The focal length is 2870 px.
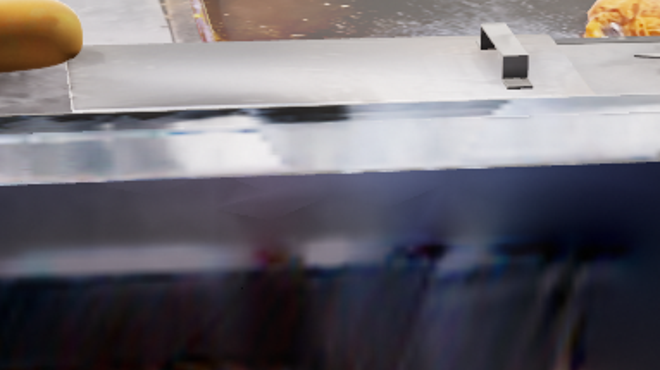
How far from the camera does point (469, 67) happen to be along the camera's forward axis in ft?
5.785

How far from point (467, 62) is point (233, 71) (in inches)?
5.75

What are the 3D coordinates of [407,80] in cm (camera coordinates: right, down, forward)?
(4.7, -6.4, 173.6)

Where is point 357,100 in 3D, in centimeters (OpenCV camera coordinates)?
(1.6, -5.0, 169.2)

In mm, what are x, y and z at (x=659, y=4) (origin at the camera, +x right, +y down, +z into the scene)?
(225, -123, 1962)

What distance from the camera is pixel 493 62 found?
1.775m

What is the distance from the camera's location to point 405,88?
5.635 feet

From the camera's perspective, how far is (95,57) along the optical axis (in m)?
1.780

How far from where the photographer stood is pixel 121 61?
5.816 ft

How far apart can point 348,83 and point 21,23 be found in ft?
0.673

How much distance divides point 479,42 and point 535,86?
10.1 centimetres

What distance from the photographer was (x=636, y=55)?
5.842 feet

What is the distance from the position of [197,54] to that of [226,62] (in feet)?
0.091

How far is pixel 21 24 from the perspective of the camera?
175.0cm

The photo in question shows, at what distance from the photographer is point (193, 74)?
174.3 centimetres

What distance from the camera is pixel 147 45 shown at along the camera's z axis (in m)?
1.809

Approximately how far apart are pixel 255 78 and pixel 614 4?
339mm
